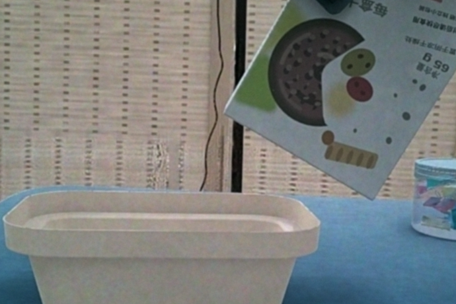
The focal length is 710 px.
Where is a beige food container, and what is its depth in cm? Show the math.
Pixel: (197, 265)
Edge pixels: (25, 254), (307, 254)
Apparent size = 307 − 25 = 282 px
True size ≈ 15.7 cm
Depth = focal length × true size ÷ apparent size = 710 × 15.7 ÷ 282 = 39.5 cm
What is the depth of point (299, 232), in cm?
40.0
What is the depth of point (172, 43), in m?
1.345
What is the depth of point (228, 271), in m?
0.411
